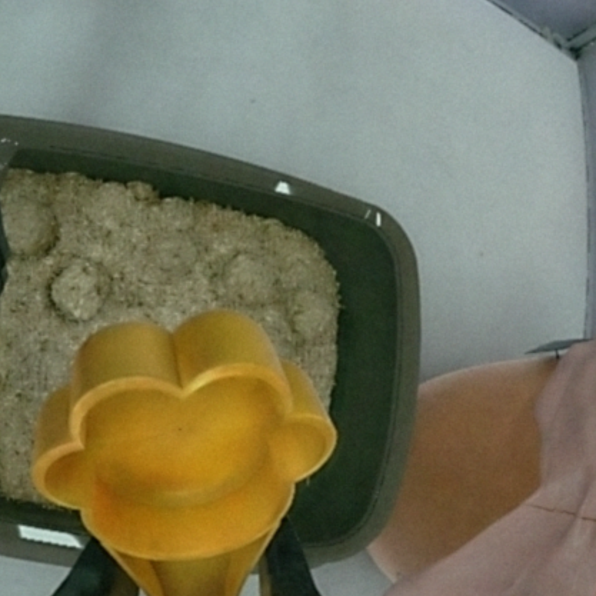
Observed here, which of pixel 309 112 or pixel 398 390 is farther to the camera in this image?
pixel 309 112

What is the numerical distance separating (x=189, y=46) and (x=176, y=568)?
41.7 centimetres

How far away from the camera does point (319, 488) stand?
392mm

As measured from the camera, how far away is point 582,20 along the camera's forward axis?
0.65 metres

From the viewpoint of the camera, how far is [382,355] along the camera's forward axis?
0.39m

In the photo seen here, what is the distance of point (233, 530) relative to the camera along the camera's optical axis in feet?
0.28

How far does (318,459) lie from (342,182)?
39.8cm

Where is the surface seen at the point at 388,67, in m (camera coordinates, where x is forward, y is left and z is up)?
(0.494, -0.093, 0.227)

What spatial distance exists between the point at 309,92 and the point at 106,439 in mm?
429

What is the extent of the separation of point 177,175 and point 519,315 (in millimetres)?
366

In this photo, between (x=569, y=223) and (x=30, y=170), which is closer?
(x=30, y=170)

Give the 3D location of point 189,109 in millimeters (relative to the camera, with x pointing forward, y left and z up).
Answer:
(404, 84, 152)

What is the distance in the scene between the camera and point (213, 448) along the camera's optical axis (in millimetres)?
85

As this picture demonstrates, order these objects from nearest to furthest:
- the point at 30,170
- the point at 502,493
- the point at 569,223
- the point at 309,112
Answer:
the point at 502,493 < the point at 30,170 < the point at 309,112 < the point at 569,223

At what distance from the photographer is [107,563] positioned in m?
0.08

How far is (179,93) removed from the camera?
0.40 metres

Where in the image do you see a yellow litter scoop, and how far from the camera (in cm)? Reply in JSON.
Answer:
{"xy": [147, 420], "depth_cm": 7.8}

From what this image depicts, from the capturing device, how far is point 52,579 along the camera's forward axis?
315 millimetres
